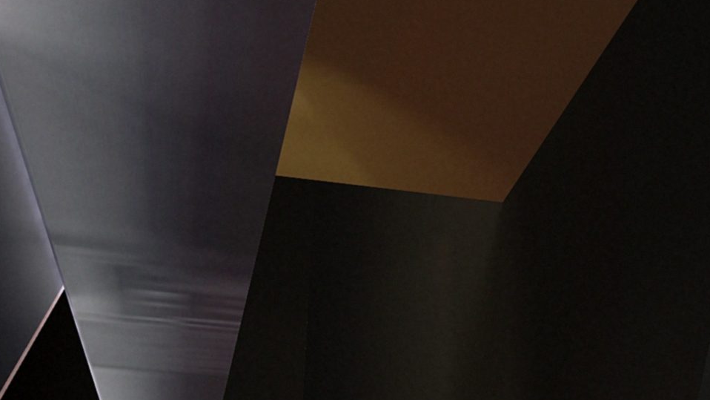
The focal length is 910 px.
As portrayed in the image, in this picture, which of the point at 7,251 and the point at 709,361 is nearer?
the point at 709,361

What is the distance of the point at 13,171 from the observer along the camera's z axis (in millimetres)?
159

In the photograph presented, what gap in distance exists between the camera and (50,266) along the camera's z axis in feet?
0.673

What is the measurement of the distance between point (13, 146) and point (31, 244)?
31 millimetres

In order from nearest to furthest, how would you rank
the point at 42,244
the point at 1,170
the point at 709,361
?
1. the point at 709,361
2. the point at 1,170
3. the point at 42,244

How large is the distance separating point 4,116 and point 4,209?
0.017 metres

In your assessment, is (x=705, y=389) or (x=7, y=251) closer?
(x=705, y=389)

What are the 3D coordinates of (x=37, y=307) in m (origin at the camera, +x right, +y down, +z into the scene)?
(-0.068, 0.023, 0.195)

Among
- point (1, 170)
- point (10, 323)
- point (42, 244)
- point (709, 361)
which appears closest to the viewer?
point (709, 361)

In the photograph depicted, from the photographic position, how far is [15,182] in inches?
6.36

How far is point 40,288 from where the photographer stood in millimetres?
196

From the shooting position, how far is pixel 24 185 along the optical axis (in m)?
0.169

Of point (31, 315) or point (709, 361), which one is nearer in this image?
point (709, 361)

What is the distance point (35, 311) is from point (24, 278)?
0.018m

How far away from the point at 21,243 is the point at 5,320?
1.5cm

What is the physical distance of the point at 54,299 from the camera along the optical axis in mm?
216

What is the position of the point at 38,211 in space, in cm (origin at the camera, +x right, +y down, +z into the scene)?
(-6.4, 0.2, 18.5)

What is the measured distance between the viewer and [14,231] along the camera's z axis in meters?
0.165

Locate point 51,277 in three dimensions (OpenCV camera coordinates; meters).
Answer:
(-0.069, 0.018, 0.209)

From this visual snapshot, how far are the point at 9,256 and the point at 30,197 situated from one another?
0.053 feet

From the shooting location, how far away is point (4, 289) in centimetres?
16.2

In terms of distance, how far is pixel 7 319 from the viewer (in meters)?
0.167

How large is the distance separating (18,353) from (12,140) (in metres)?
0.048
